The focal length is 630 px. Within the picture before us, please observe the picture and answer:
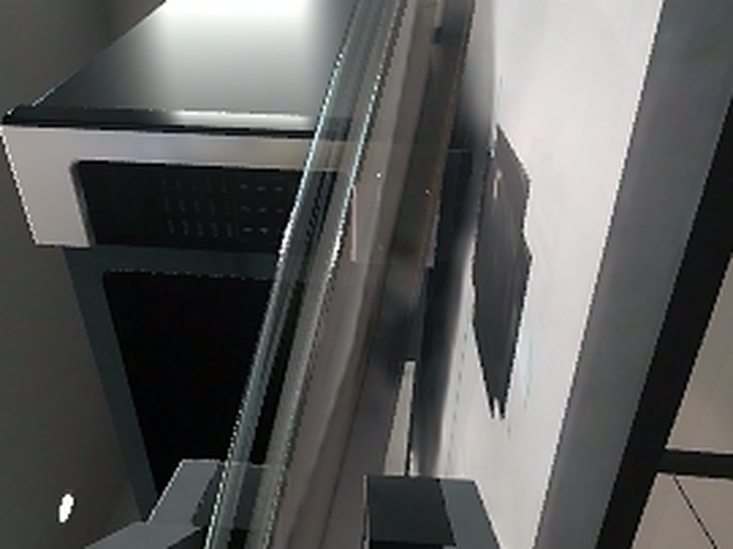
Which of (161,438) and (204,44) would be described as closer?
(204,44)

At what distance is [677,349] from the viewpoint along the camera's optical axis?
0.271 m

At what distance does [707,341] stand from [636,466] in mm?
1493

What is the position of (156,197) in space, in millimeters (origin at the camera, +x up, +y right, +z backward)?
(57, -152, -435)

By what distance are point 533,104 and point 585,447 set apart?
0.155 metres

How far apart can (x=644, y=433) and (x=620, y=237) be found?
13.2cm

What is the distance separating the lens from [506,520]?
32.7 centimetres

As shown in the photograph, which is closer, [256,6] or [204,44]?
[204,44]

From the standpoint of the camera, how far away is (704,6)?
165mm

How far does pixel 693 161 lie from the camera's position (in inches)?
7.38

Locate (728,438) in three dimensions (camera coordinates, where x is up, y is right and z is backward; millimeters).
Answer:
(-364, 818, -1522)

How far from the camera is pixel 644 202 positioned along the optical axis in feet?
0.639

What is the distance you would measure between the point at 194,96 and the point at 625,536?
38.9cm

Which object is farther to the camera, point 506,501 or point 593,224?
point 506,501

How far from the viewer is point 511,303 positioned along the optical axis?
1.085 ft

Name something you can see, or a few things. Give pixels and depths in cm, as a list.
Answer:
- glass plate (392, 52): 6.4 cm

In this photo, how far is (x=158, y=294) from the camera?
652 millimetres

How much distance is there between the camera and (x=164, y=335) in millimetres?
678
